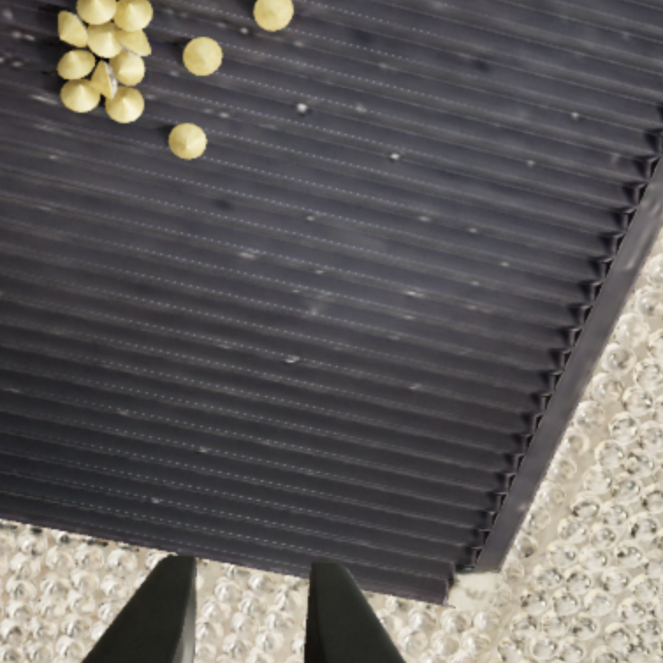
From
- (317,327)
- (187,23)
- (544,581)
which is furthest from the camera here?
(544,581)

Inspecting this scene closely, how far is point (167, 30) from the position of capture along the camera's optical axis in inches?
7.70

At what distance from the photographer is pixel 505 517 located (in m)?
0.25

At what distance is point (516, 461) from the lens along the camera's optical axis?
0.24 meters

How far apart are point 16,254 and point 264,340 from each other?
1.89 inches

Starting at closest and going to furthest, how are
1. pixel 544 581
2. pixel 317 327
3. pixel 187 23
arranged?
pixel 187 23 < pixel 317 327 < pixel 544 581

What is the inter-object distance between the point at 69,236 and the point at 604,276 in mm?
96

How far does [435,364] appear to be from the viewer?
9.06 inches

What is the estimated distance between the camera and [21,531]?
261 mm

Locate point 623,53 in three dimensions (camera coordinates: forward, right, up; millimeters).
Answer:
(201, 47, 45)

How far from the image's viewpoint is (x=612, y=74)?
0.20m

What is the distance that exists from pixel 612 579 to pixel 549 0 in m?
0.13

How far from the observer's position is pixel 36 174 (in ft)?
0.68

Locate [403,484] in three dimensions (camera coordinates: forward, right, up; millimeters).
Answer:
(246, 14, -31)

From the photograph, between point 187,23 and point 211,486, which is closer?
point 187,23

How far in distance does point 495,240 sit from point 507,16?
0.133 feet

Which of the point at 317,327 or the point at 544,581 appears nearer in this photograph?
the point at 317,327

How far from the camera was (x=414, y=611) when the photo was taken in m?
0.27

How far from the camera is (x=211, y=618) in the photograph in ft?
0.89

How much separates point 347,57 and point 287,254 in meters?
0.04

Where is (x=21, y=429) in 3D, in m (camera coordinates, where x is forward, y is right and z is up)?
(0.235, -0.060, -0.019)

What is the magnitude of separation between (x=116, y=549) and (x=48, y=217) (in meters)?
0.09

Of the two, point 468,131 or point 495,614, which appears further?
point 495,614
